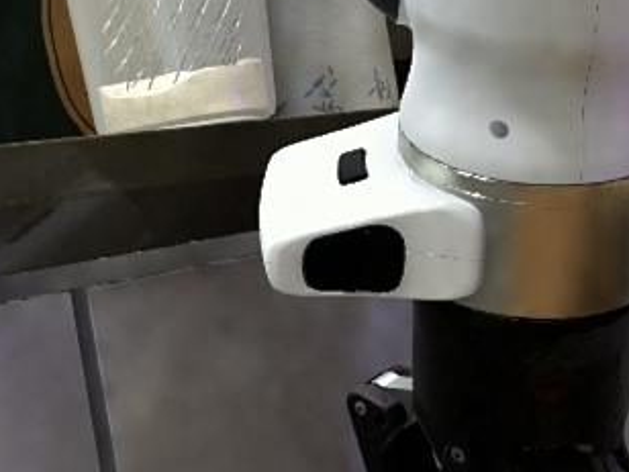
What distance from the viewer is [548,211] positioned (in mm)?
468

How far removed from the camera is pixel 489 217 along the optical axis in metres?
0.47

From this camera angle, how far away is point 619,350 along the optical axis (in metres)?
0.51

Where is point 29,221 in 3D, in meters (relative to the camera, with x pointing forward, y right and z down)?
(0.502, -0.091, -0.005)

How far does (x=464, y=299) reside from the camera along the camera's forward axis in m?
0.49

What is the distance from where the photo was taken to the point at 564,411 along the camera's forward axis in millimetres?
513

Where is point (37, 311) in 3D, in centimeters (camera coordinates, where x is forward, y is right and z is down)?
(51.8, -9.1, 2.5)

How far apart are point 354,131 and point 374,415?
117 millimetres

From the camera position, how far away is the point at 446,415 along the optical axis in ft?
1.73

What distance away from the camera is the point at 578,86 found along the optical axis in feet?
1.48

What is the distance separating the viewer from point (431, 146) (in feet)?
1.57

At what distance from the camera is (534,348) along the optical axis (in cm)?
49.9

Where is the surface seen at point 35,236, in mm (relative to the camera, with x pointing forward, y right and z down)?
(504, -89, 0)

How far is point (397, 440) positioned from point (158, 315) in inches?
4.54
